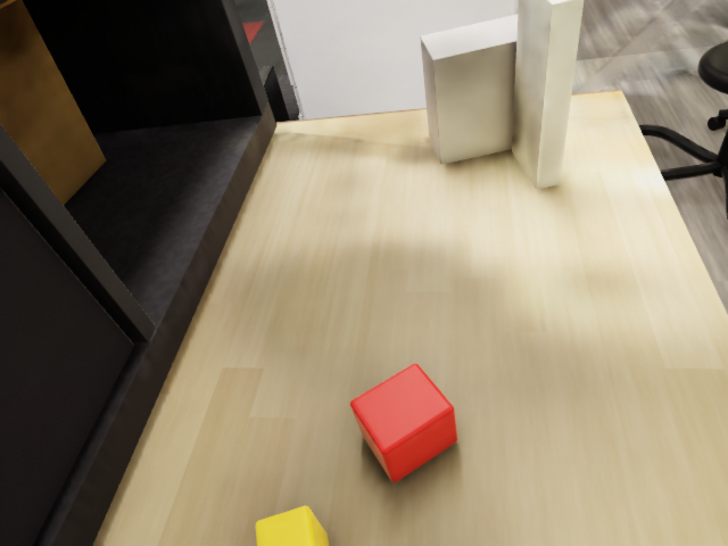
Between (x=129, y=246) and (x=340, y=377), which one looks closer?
(x=340, y=377)

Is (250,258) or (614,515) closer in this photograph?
(614,515)

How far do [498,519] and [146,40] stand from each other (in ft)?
1.98

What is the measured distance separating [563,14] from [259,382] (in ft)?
1.25

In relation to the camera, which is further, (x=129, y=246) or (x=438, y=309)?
(x=129, y=246)

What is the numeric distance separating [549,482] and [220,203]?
392 millimetres

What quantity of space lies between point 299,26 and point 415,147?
4.481ft

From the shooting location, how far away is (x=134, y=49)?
1.943ft

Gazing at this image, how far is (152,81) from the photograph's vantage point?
0.62 metres

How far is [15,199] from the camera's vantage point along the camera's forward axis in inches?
11.84

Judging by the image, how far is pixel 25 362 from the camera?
0.30 metres

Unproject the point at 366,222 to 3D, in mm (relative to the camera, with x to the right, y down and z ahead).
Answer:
(3, -53, 529)

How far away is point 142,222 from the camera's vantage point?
520 mm

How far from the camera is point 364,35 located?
5.732 feet

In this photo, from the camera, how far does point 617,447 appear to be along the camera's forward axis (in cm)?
32.8

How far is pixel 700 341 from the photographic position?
0.37 meters

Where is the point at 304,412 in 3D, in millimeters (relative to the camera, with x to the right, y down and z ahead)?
(-46, 106, 385)
